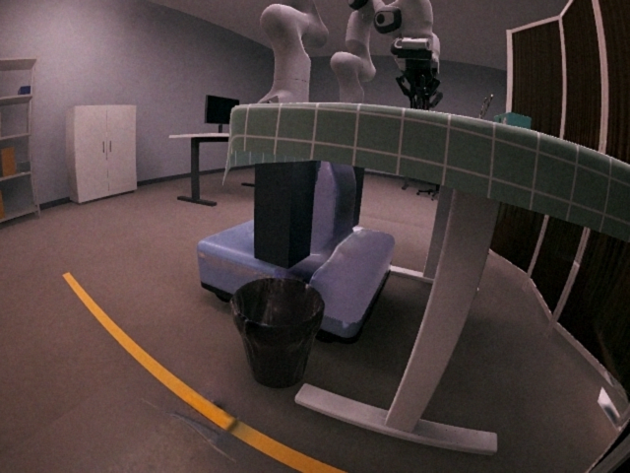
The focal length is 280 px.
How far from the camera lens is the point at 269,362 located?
2.277 ft

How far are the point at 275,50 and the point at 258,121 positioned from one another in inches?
22.73

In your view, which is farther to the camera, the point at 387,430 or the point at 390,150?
the point at 387,430

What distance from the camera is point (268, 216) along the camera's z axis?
857 millimetres

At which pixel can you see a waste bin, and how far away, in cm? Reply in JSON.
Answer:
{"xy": [291, 314], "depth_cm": 87.0}

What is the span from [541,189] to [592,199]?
0.214 feet

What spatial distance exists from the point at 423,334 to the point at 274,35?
33.60 inches

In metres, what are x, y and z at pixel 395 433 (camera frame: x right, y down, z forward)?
(0.209, 0.512, 0.582)

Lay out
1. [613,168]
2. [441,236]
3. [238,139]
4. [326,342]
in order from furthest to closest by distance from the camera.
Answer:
[441,236], [326,342], [238,139], [613,168]

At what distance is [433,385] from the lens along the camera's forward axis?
0.51m

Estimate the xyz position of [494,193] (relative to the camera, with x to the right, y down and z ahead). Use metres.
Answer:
(0.171, -0.041, 0.226)

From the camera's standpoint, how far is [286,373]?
725 mm

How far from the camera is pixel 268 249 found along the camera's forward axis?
893mm

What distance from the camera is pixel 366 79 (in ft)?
3.82

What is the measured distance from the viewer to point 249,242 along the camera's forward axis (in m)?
1.07

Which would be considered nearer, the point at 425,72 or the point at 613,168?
the point at 613,168

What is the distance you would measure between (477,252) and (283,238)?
57.3 centimetres

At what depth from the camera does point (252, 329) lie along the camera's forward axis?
2.091ft
